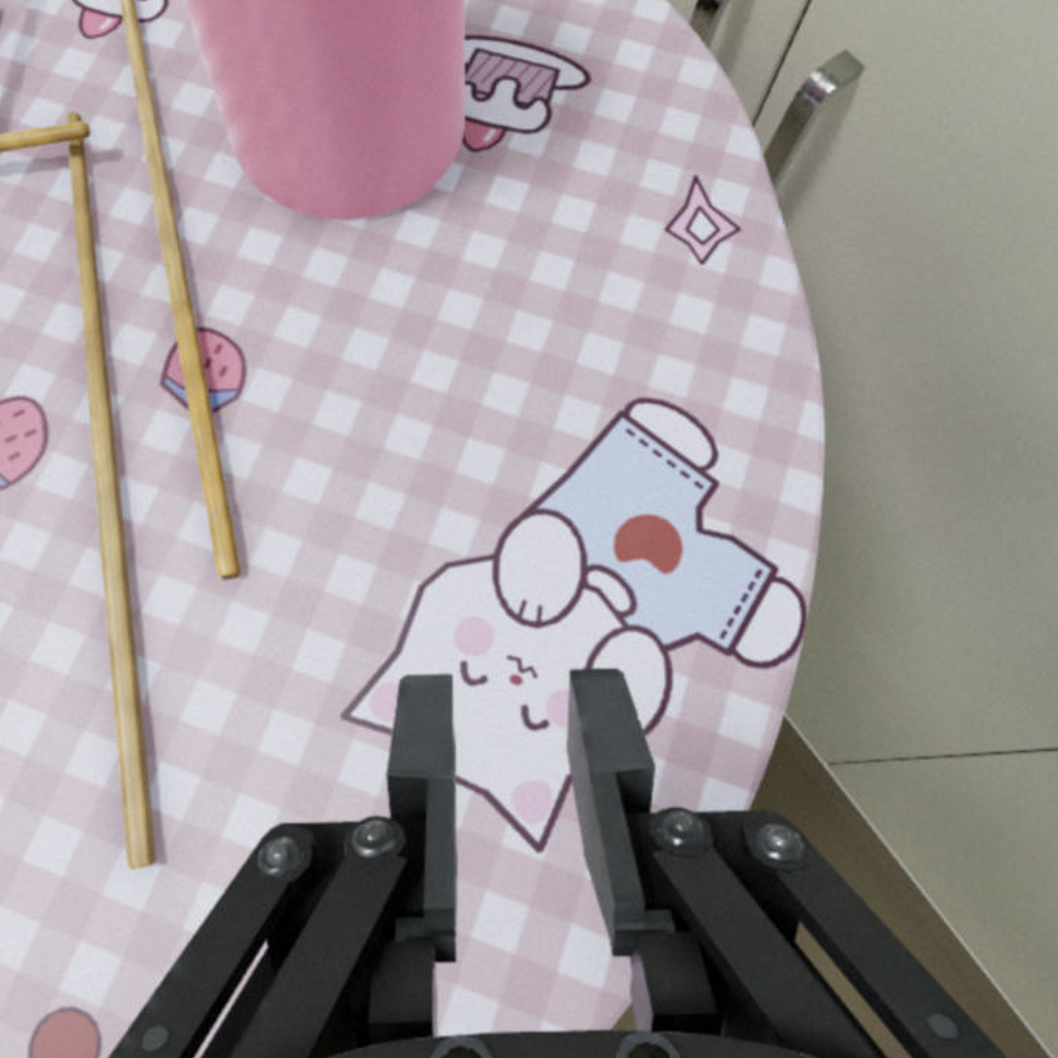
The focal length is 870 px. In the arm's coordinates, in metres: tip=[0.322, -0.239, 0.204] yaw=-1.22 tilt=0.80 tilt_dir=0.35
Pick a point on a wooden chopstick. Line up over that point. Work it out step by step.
Wooden chopstick: pixel (178, 280)
Spot straight below the gripper: (482, 750)
Offset right in the picture ≈ -0.100 m
Offset up in the picture ≈ 0.153 m
Picture right, in the arm's axes = (cos(yaw), sin(yaw)) = (cos(-1.22), sin(-1.22)) = (0.344, -0.939)
Picture up, in the arm's axes = (-sin(yaw), cos(yaw)) = (0.939, 0.344)
Move = offset right × picture right + offset up × picture up = -0.100 × (0.344, -0.939) + 0.153 × (0.939, 0.344) = (0.109, 0.147) m
Goal = tip + move = (0.322, -0.239) + (0.109, 0.147) = (0.431, -0.092) m
Distance to move = √(0.109² + 0.147²) = 0.183 m
Lined up before moving (within 0.02 m)? 0.183 ≥ 0.02, so no
